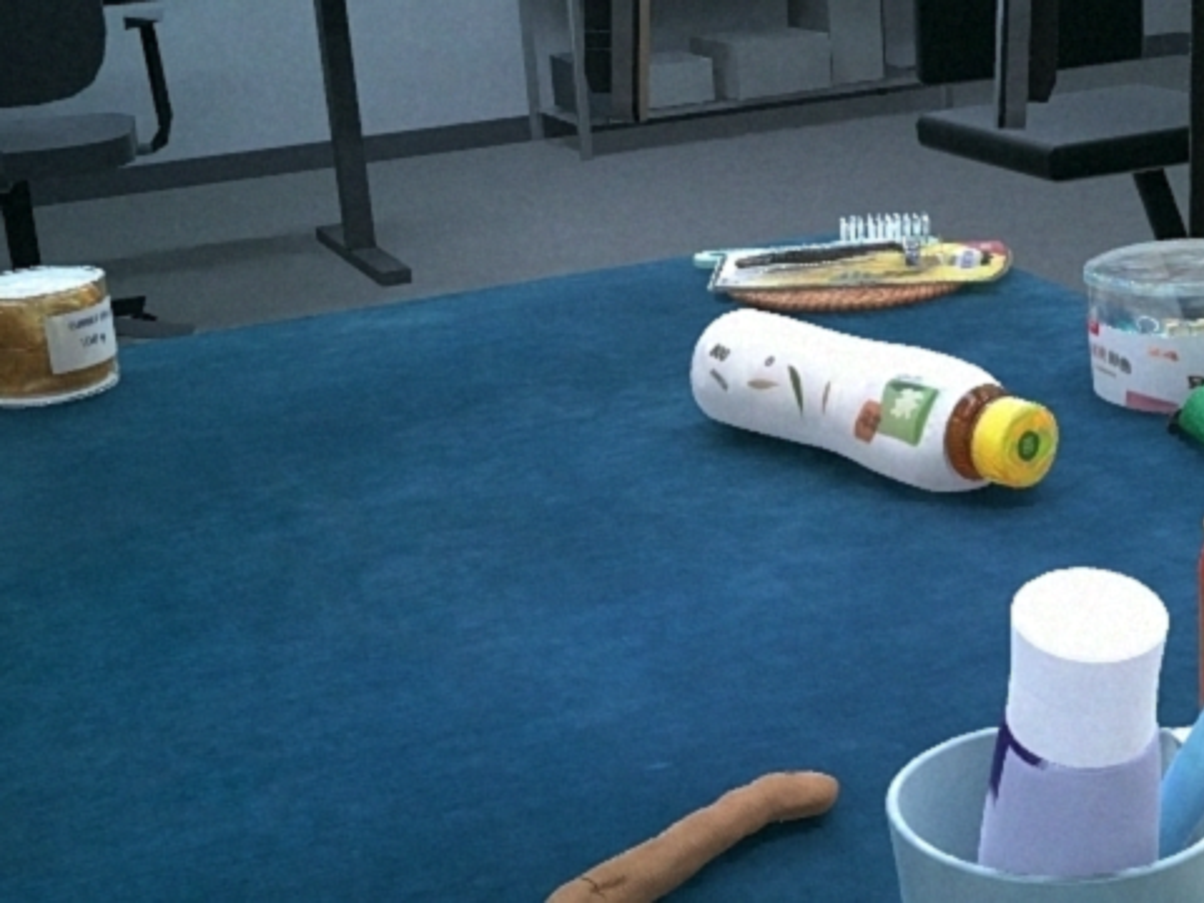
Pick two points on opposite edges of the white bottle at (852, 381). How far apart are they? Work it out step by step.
Physical size ~ 5.8 cm
Opposite edges: (830, 450), (867, 340)
Size in pixels = sqrt((867 - 830)**2 + (450 - 340)**2) = 116 px
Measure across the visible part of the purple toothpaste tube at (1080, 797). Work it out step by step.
Physical size ~ 3.7 cm
Opposite edges: (988, 788), (1160, 805)
Size in pixels = sqrt((1160 - 988)**2 + (805 - 788)**2) = 173 px
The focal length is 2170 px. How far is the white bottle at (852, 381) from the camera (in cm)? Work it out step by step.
Depth = focal length * physical size / size in pixels = 2170 * 5.8 / 116 = 108.5 cm
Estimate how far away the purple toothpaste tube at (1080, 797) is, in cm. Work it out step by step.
Depth = focal length * physical size / size in pixels = 2170 * 3.7 / 173 = 46.4 cm
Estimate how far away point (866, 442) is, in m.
1.039
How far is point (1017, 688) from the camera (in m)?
0.455
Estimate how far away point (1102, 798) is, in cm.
45.7
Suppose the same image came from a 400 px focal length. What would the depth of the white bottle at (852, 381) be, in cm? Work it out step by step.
Depth = focal length * physical size / size in pixels = 400 * 5.8 / 116 = 20.0 cm
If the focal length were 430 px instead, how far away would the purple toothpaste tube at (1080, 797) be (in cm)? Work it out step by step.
Depth = focal length * physical size / size in pixels = 430 * 3.7 / 173 = 9.2 cm
